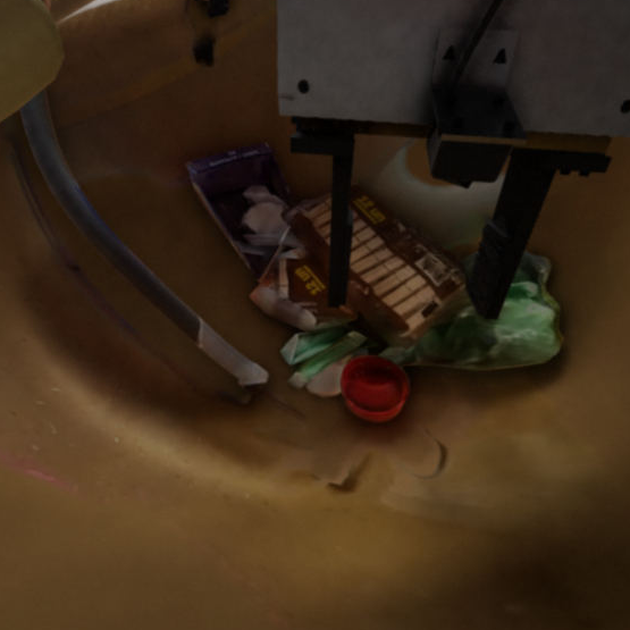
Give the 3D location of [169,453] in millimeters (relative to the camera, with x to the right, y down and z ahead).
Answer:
(-89, 84, 227)

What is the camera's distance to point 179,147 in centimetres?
33.2

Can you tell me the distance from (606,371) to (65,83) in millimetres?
401

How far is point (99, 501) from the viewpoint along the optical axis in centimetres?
17.1

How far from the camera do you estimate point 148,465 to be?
21.0 cm

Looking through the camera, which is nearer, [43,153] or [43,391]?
[43,391]

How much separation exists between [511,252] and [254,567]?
183 mm

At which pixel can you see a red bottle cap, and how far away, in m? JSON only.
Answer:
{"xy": [364, 383], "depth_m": 0.287}

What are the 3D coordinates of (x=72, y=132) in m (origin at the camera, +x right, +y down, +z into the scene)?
(-0.184, -0.139, 0.272)

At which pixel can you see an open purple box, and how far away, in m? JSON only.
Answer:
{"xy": [258, 164], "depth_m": 0.335}

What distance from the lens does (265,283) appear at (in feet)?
1.063

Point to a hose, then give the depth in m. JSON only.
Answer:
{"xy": [80, 211], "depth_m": 0.236}

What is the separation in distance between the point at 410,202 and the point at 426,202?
1.6 cm

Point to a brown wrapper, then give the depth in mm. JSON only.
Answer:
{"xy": [304, 280], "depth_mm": 322}

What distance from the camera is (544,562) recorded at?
12.9 centimetres

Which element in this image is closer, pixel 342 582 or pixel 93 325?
pixel 342 582

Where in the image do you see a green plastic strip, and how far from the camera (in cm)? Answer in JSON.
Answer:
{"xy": [319, 364], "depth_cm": 29.9}

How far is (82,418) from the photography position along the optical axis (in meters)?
0.213

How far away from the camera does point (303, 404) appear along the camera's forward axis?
28.4 cm

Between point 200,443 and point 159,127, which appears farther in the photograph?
point 159,127

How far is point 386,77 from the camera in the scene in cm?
13.1

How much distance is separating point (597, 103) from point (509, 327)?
145 mm
